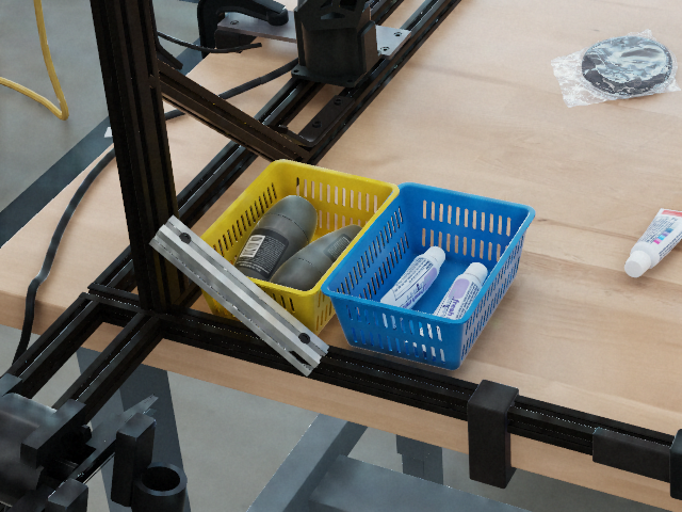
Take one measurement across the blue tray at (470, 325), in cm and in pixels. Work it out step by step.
True size ≈ 12.5 cm
Opposite edges: (348, 252), (505, 292)
Apparent size = √((505 − 348)² + (292 − 252)²) = 162 px
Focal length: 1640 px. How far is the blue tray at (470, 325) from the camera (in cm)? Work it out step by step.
Distance = focal length × true size / apparent size = 1640 × 12.5 / 162 = 126.5 cm
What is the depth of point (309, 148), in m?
1.413
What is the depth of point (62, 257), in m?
1.343
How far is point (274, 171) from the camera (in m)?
1.322
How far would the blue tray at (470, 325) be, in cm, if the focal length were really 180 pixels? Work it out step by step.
Distance = focal length × true size / apparent size = 180 × 12.5 / 162 = 13.9 cm
